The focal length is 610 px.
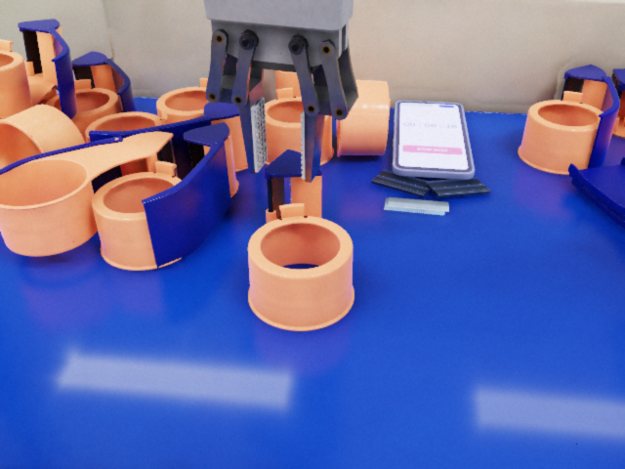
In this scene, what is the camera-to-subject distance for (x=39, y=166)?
514mm

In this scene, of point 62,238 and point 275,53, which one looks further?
point 62,238

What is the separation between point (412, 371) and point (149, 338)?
18.2 centimetres

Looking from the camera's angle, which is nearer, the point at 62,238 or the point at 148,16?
the point at 62,238

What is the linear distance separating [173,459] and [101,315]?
142 mm

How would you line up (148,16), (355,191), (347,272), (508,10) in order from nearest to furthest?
1. (347,272)
2. (355,191)
3. (508,10)
4. (148,16)

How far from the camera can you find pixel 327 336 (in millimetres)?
429

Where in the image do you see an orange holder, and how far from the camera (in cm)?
(588, 119), 63.7 cm

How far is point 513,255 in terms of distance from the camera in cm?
50.5

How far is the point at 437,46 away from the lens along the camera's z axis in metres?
0.71

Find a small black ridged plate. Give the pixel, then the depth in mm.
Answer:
(463, 188), 583 mm

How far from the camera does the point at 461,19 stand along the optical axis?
26.99 inches

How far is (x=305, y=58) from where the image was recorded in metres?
0.40

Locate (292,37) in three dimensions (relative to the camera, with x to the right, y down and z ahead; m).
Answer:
(-0.013, -0.130, 0.406)

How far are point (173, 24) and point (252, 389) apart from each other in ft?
1.63

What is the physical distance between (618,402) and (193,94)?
1.677 ft

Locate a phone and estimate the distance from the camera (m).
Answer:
[434,132], 0.669 m

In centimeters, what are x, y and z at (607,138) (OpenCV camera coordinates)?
(28.9, -9.4, 60.0)

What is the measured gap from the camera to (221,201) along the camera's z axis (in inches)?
21.38

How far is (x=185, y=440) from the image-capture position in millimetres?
360
